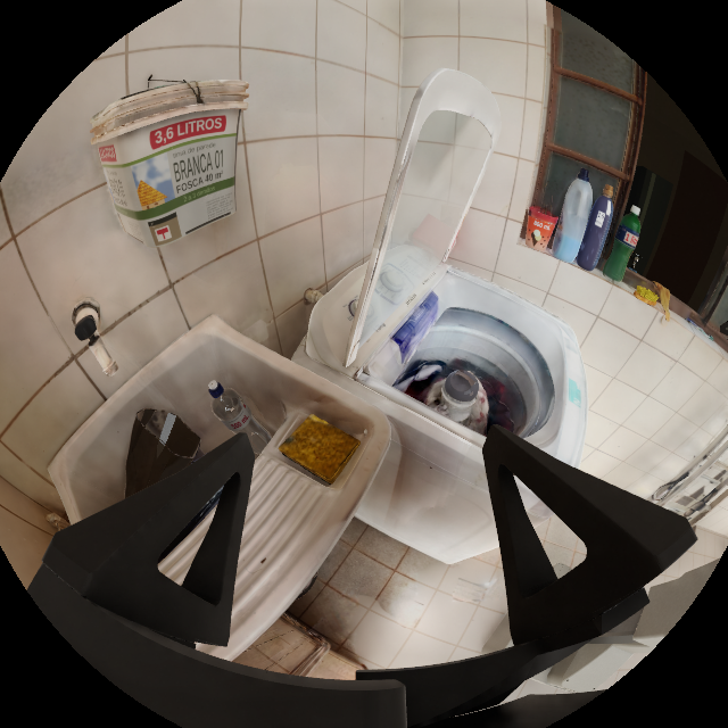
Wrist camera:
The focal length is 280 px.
[request] Where along the depth axis is the hanging white paint bucket @ (155, 160), counting from the camera? [cm] Roughly is fine.
[reply] roughly 17 cm
[request] Could you figure out which of pixel (304, 427) and pixel (580, 209) is farther away?
[reply] pixel (580, 209)
[request] Is it the case that pixel (577, 418) is closer to the camera than the washing machine lid @ (440, 168)? Write 1 for yes and 0 for no.
[reply] 0
[request] Which is further into the scene, the green bottle @ (615, 267) or pixel (264, 486)?
[reply] the green bottle @ (615, 267)
[request] So how far away from us is the dark purple bottle @ (589, 255) in this picture? [cm] Roughly is fine.
[reply] roughly 67 cm
[request] Which is the more distant of pixel (273, 440) and pixel (406, 454)?
[reply] pixel (406, 454)
[request] Tell me if pixel (298, 556) is nearer to the camera than 42 cm. Write 1 for yes and 0 for no.
[reply] 1
[request] need distance the green bottle @ (615, 267) to the hanging white paint bucket @ (155, 160)
[cm] Roughly is fine.
[reply] roughly 117 cm
